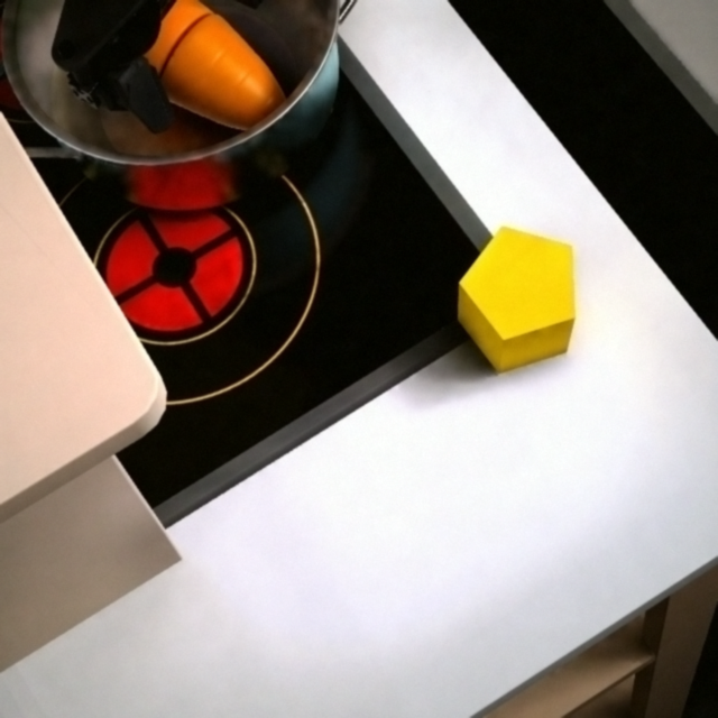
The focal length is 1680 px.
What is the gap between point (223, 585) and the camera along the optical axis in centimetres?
57.2

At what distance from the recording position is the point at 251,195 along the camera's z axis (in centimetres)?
62.5

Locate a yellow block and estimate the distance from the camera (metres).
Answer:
[521, 282], 0.556 metres

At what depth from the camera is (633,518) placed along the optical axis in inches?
22.22

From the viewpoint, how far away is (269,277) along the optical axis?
611mm

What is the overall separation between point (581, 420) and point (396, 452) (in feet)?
0.213

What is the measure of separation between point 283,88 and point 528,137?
95 millimetres

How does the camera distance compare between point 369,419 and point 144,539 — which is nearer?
point 144,539

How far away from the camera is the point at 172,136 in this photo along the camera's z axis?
2.091ft

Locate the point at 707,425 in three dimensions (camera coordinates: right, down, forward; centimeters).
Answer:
(11.9, 2.3, 57.4)

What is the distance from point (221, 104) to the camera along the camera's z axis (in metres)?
0.612

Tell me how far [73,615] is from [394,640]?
0.108 metres

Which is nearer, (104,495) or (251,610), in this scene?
(104,495)

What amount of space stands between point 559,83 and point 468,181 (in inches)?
26.66

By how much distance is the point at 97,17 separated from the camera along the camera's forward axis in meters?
0.556

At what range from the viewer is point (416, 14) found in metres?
0.652

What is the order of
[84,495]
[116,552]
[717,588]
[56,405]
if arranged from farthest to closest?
[717,588], [116,552], [84,495], [56,405]

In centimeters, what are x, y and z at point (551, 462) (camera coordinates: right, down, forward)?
(6.6, 3.5, 57.5)
